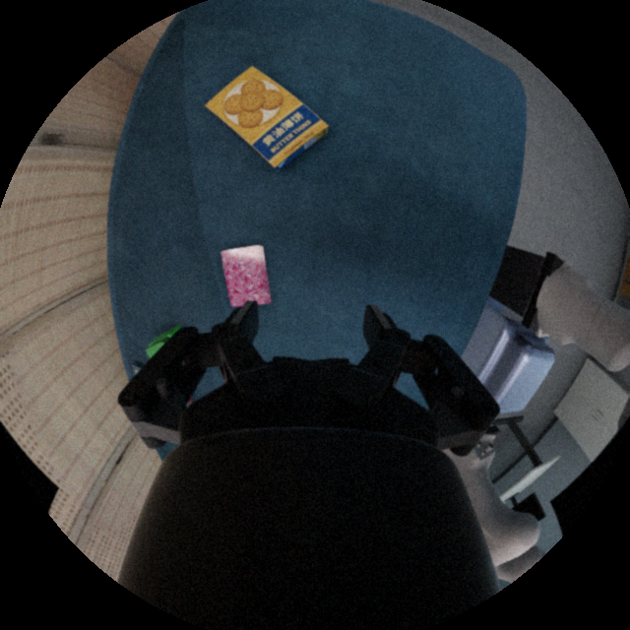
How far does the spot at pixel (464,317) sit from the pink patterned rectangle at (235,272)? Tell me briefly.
Approximately 386 mm.
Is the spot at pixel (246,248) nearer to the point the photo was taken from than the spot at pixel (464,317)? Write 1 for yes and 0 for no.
1
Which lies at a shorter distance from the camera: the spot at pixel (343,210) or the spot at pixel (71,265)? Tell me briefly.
The spot at pixel (343,210) is closer to the camera.
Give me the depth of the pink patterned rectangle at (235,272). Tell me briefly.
Roughly 311 mm from the viewpoint.
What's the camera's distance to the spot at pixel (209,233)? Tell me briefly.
Roughly 293 mm from the viewpoint.
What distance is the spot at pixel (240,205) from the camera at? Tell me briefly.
Somewhere near 279 mm.
